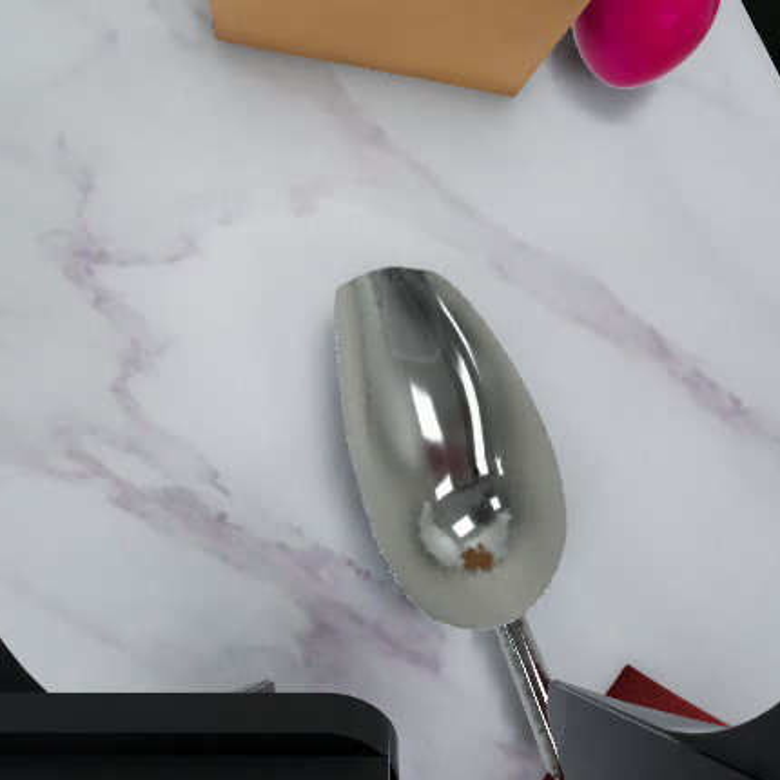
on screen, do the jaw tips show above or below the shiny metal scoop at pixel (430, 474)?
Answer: below
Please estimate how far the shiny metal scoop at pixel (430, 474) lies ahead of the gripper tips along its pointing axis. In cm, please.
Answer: roughly 15.9 centimetres
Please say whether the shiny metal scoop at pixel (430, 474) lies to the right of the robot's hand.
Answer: yes
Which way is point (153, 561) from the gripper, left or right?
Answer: left
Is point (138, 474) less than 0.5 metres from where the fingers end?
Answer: yes
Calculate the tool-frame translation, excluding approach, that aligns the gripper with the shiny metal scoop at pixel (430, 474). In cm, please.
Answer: 1.4 centimetres right, 2.1 centimetres down
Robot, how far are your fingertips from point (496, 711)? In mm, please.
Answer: roughly 205 millimetres
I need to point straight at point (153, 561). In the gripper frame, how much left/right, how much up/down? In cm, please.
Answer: 12.9 centimetres left, 5.0 centimetres down
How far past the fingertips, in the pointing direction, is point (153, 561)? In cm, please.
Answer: roughly 11.6 centimetres
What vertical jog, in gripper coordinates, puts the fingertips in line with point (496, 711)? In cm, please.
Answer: 15.7 centimetres down
